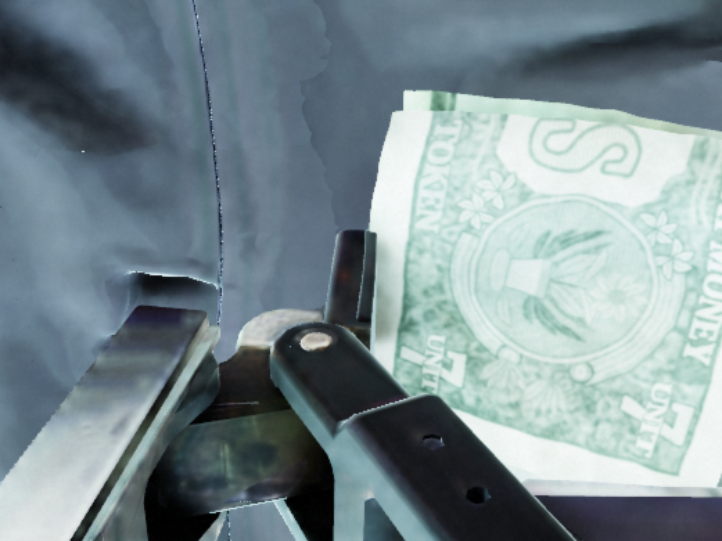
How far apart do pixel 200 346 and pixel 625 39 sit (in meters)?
0.138

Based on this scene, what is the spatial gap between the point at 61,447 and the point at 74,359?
0.503 feet

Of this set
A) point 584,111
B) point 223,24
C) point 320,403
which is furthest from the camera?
point 223,24

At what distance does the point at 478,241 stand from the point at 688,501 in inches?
2.65

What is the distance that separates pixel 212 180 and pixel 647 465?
0.119 metres

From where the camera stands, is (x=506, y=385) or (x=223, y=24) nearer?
(x=506, y=385)

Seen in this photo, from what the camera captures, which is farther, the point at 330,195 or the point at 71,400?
the point at 330,195

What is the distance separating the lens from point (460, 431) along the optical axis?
0.312ft

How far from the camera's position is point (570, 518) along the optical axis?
0.308 ft

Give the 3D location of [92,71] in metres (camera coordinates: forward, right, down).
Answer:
(0.207, -0.061, -0.046)

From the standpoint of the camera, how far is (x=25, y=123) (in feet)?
0.663

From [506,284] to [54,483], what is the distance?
0.292ft

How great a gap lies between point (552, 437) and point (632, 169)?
0.049m

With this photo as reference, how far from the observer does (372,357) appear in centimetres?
11.5

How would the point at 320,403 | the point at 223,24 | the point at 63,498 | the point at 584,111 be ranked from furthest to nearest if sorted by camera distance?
1. the point at 223,24
2. the point at 584,111
3. the point at 320,403
4. the point at 63,498

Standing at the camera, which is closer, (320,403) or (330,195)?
(320,403)

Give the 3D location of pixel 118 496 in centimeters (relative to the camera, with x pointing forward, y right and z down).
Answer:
(9.1, -2.4, 2.2)

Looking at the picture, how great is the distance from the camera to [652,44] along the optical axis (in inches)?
8.05

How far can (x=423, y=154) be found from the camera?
149 mm

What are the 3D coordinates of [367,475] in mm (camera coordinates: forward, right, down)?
(94, 1, 21)

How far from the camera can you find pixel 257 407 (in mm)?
117

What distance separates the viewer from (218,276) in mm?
224

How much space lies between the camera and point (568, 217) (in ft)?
0.487
